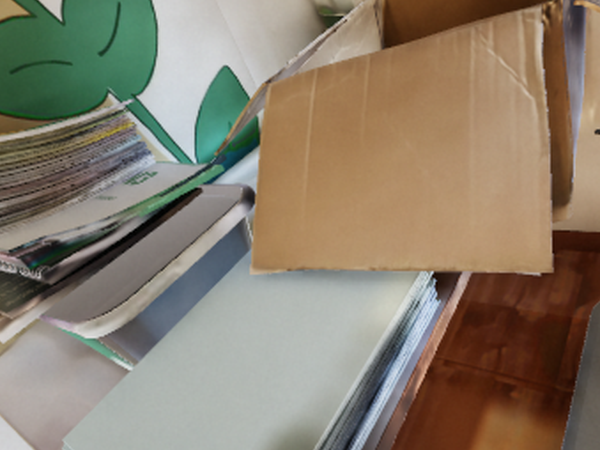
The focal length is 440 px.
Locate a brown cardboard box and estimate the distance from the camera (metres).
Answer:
(402, 137), 0.370 metres

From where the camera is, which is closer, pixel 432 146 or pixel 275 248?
pixel 432 146

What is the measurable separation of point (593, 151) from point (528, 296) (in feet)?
1.432

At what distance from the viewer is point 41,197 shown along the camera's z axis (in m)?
0.515

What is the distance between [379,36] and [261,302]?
1.923 feet

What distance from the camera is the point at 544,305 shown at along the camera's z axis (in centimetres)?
117.5

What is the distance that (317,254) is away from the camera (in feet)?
1.298

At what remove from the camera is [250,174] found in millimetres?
860

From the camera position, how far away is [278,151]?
0.448 m

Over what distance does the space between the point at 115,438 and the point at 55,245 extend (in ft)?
0.564

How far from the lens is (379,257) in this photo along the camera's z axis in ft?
1.174

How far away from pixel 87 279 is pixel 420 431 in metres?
0.897

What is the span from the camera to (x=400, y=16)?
76.4 centimetres

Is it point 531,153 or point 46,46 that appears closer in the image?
point 531,153

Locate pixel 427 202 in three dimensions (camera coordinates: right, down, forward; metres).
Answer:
(0.104, -0.018, 0.345)

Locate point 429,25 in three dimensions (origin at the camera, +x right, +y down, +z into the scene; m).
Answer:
(0.232, -0.353, 0.752)

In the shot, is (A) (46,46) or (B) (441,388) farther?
(B) (441,388)

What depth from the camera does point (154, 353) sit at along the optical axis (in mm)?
404
